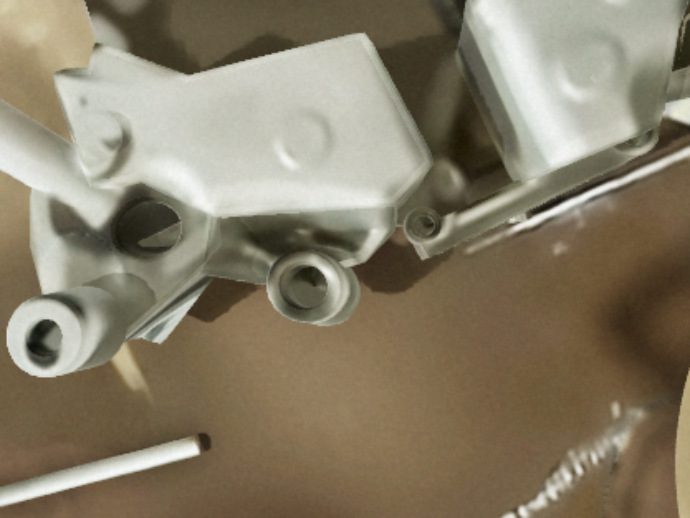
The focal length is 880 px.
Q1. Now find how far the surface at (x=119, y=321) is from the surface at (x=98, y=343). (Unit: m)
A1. 0.012 m

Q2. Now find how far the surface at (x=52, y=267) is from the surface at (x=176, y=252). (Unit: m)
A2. 0.033 m

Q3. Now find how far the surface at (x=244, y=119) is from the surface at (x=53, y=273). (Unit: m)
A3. 0.062 m

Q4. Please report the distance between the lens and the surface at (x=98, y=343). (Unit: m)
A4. 0.203 m

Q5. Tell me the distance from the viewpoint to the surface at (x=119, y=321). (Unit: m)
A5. 0.214 m

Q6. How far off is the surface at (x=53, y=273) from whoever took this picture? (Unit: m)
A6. 0.218 m

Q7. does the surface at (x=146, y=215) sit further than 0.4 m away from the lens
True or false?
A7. False

